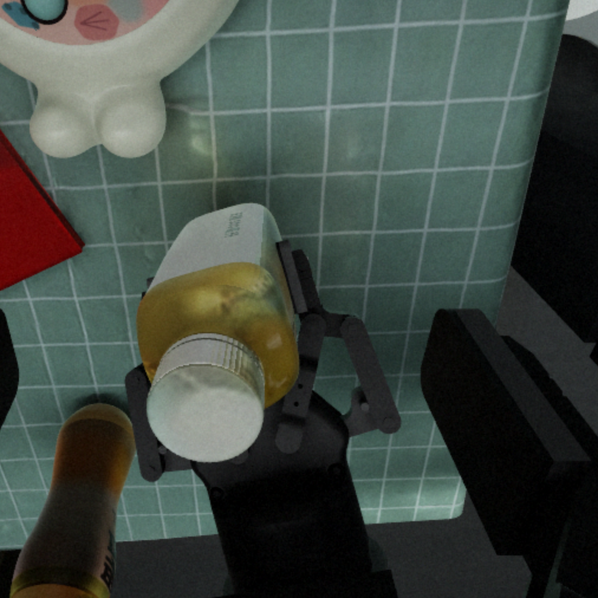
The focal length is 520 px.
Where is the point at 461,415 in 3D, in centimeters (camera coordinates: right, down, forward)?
(2.7, 2.0, 10.0)

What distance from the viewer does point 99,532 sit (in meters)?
0.365

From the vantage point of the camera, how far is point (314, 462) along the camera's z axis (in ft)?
0.896

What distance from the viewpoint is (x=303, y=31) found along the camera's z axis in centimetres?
31.2

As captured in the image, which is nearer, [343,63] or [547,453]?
[547,453]

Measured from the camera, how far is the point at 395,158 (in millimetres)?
370

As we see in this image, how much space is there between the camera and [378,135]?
0.359 metres

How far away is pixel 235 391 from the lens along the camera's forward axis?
177 mm

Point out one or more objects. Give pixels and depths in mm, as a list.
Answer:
- orange drink bottle (56, 561): 334 mm
- yellow drink bottle (225, 285): 204 mm

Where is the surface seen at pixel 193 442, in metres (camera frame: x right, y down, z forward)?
(-0.038, 0.049, 0.184)

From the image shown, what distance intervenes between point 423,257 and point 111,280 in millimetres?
243

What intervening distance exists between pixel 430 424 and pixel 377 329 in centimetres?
13.1

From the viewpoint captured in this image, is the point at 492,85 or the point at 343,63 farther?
the point at 492,85

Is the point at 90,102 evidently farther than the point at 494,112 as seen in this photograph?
No

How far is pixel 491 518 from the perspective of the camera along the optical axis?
0.091 meters

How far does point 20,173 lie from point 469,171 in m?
0.311

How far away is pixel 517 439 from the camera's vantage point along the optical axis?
3.27 inches

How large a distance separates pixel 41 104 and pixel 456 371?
0.277 m
